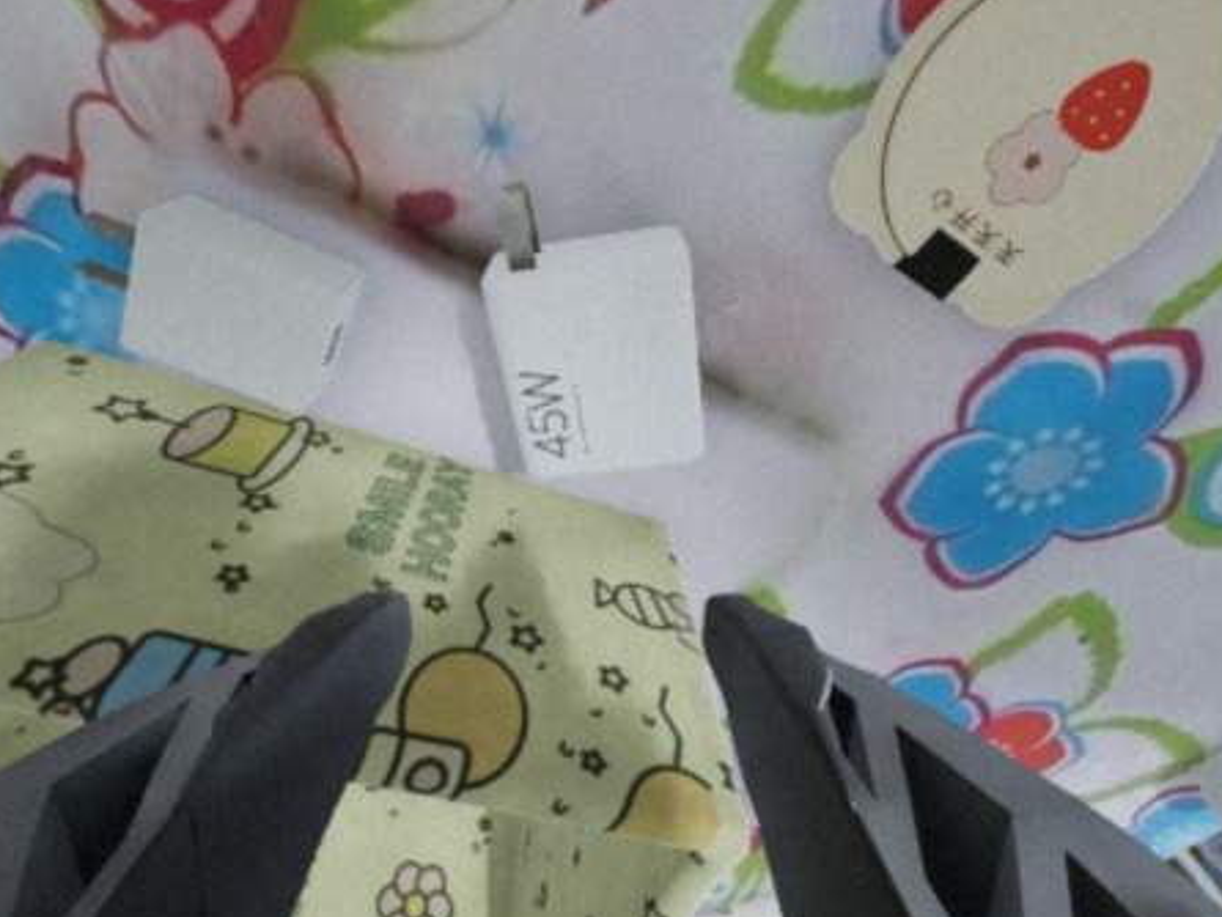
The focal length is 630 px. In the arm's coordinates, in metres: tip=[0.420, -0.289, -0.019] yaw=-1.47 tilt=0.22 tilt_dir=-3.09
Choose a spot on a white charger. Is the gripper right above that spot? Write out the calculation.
White charger: pixel (591, 396)
Spot straight below the gripper: (564, 385)
Gap right in the picture ~ 0.007 m
Gap up in the picture ~ -0.003 m
Picture right, in the arm's axes = (cos(yaw), sin(yaw)) = (cos(-1.47), sin(-1.47)) = (0.101, -0.995)
Picture up, in the arm's axes = (-sin(yaw), cos(yaw)) = (0.995, 0.101)
Move = gap right * picture right + gap up * picture up = 0.007 * (0.101, -0.995) + (-0.003) * (0.995, 0.101) = (-0.002, -0.007) m
Goal = tip + move = (0.420, -0.289) + (-0.002, -0.007) = (0.418, -0.296) m
Distance to move = sqrt((-0.002)**2 + (-0.007)**2) = 0.007 m
Lined up (within 0.02 m)? 0.007 < 0.02, so yes
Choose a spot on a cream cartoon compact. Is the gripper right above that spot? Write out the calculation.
Cream cartoon compact: pixel (1003, 138)
Spot straight below the gripper: (564, 385)
Gap right in the picture ~ 0.098 m
Gap up in the picture ~ 0.053 m
Picture right, in the arm's axes = (cos(yaw), sin(yaw)) = (cos(-1.47), sin(-1.47)) = (0.101, -0.995)
Picture up, in the arm's axes = (-sin(yaw), cos(yaw)) = (0.995, 0.101)
Move = gap right * picture right + gap up * picture up = 0.098 * (0.101, -0.995) + 0.053 * (0.995, 0.101) = (0.063, -0.092) m
Goal = tip + move = (0.420, -0.289) + (0.063, -0.092) = (0.483, -0.381) m
Distance to move = sqrt(0.063**2 + (-0.092)**2) = 0.112 m
Lined up (within 0.02 m)? 0.112 >= 0.02, so no
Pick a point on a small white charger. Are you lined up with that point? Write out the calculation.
Small white charger: pixel (262, 308)
Spot straight below the gripper: (564, 385)
Gap right in the picture ~ -0.071 m
Gap up in the picture ~ 0.017 m
Picture right, in the arm's axes = (cos(yaw), sin(yaw)) = (cos(-1.47), sin(-1.47)) = (0.101, -0.995)
Picture up, in the arm's axes = (-sin(yaw), cos(yaw)) = (0.995, 0.101)
Move = gap right * picture right + gap up * picture up = -0.071 * (0.101, -0.995) + 0.017 * (0.995, 0.101) = (0.010, 0.072) m
Goal = tip + move = (0.420, -0.289) + (0.010, 0.072) = (0.430, -0.217) m
Distance to move = sqrt(0.010**2 + 0.072**2) = 0.073 m
Lined up (within 0.02 m)? 0.073 >= 0.02, so no
